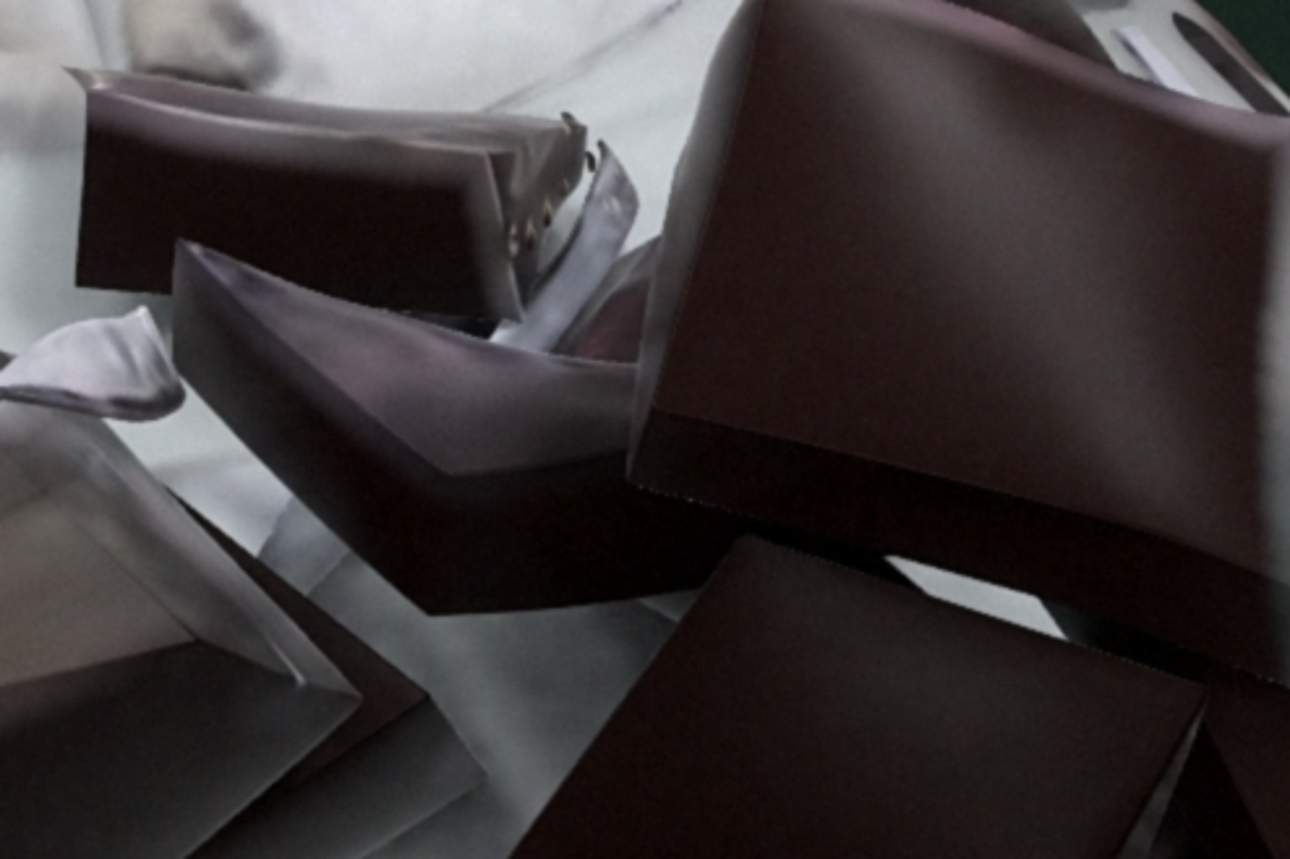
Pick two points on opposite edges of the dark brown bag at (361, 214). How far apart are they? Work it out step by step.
Actual span ≈ 32.9 cm
Endpoints: (81, 188), (626, 240)
Span in pixels = √((626 − 81)² + (240 − 188)²) = 547 px
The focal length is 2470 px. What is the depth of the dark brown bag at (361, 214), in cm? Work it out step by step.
Depth = focal length × actual span ÷ span in pixels = 2470 × 32.9 ÷ 547 = 148.6 cm
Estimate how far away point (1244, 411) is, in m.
1.061
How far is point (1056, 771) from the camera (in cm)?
98.9
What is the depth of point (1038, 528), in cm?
104.8
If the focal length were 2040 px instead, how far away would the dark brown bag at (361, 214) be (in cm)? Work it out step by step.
Depth = focal length × actual span ÷ span in pixels = 2040 × 32.9 ÷ 547 = 122.7 cm
